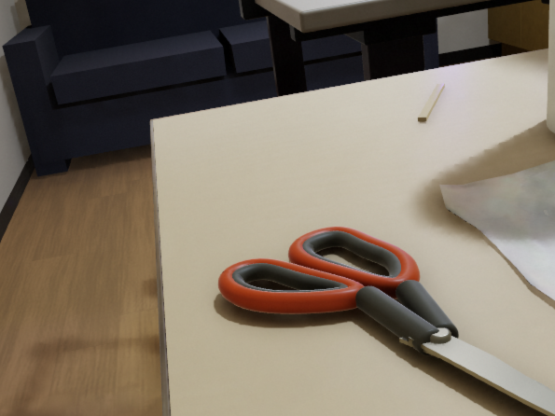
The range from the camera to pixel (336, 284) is 12.0 inches.
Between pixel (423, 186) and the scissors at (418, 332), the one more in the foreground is the scissors at (418, 332).
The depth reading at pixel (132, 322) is 77.1 inches.
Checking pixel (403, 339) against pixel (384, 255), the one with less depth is pixel (403, 339).
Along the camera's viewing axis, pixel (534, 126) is 19.7 inches out.
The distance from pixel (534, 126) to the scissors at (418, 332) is 11.0 inches.
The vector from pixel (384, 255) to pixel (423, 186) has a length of 4.2 inches.
